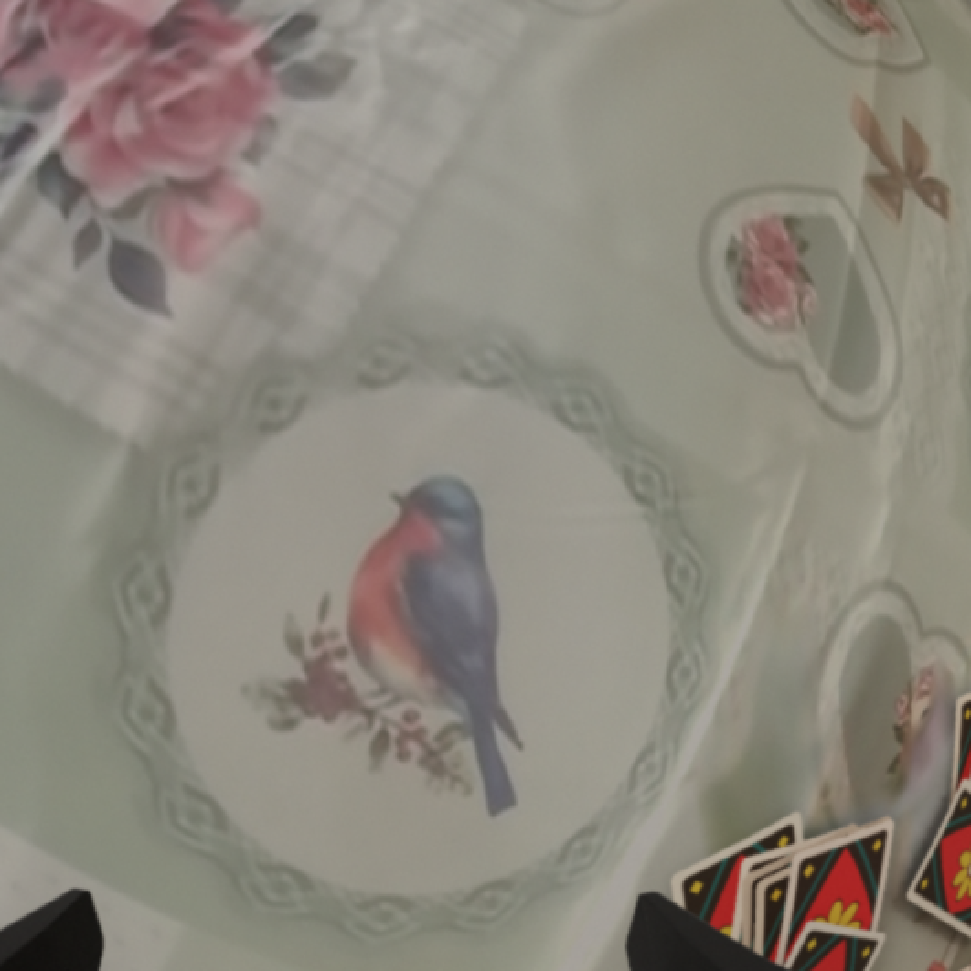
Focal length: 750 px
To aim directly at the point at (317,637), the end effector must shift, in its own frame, up.
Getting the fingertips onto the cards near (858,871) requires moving 17.6 cm to the right, 9.3 cm down and 8.3 cm forward.
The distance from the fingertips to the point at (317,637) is 9.1 cm.
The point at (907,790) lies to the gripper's right.
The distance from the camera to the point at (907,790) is 21.0 cm.
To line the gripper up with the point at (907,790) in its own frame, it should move 20.7 cm to the right and 7.5 cm down.
